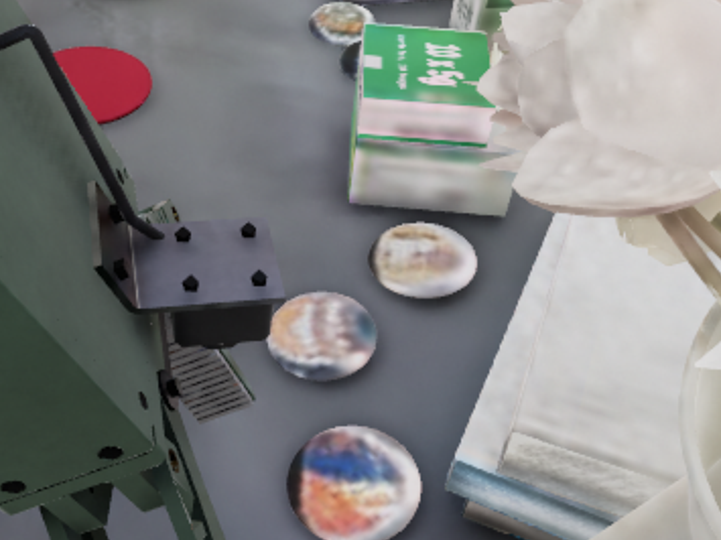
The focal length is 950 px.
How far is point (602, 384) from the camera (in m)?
0.38
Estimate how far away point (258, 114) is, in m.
0.63
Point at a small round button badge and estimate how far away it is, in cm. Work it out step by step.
Location: (323, 478)
Edge pixels: (286, 486), (420, 486)
Apparent size = 420 - 286 = 134 px
Actual size ≈ 6.0 cm
Distance = focal length × actual size / apparent size = 950 × 6.0 / 134 = 42.5 cm
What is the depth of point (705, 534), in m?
0.21
